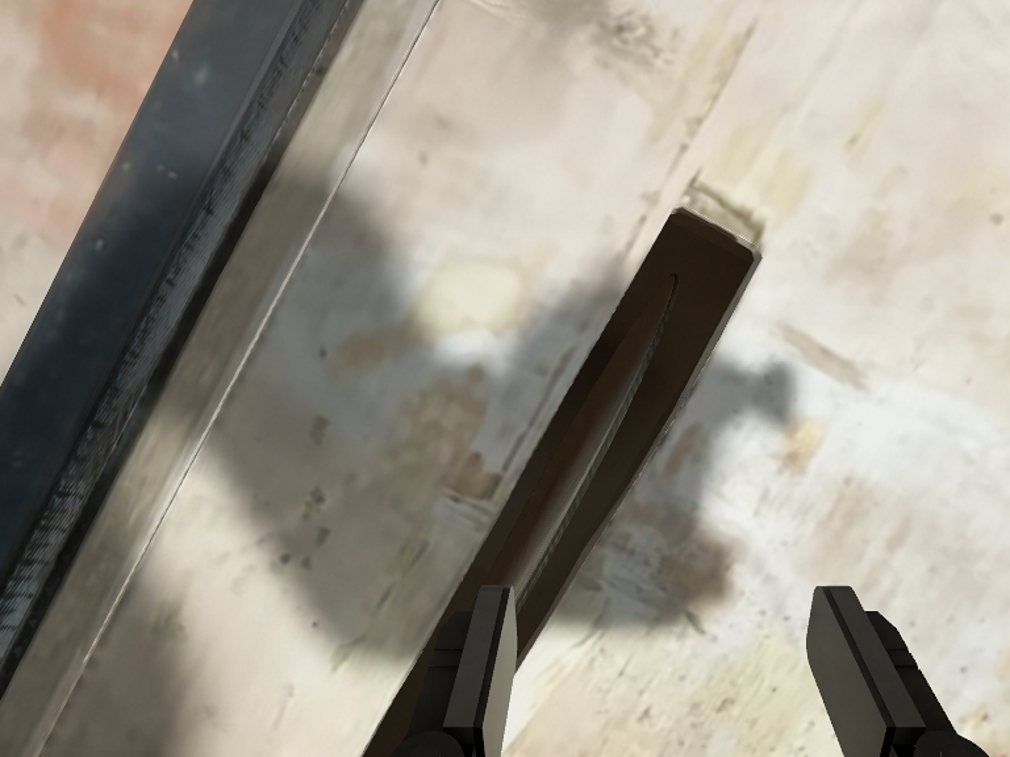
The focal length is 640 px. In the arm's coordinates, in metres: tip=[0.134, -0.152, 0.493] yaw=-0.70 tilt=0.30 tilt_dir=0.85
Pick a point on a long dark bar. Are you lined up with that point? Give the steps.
Long dark bar: pixel (120, 308)
Where the gripper would land: (613, 384)
Error right in the picture ~ -0.193 m
Error up in the picture ~ 0.070 m
Picture right, in the arm's axes = (cos(yaw), sin(yaw)) = (cos(-0.70), sin(-0.70)) = (0.765, -0.644)
Picture up, in the arm's axes = (-sin(yaw), cos(yaw)) = (0.644, 0.765)
Move = error right * picture right + error up * picture up = -0.193 * (0.765, -0.644) + 0.070 * (0.644, 0.765) = (-0.103, 0.178) m
Target = tip + move = (0.134, -0.152) + (-0.103, 0.178) = (0.031, 0.026) m
Distance to move = sqrt((-0.103)**2 + 0.178**2) = 0.206 m
Lined up (within 0.02 m)? 0.206 >= 0.02, so no
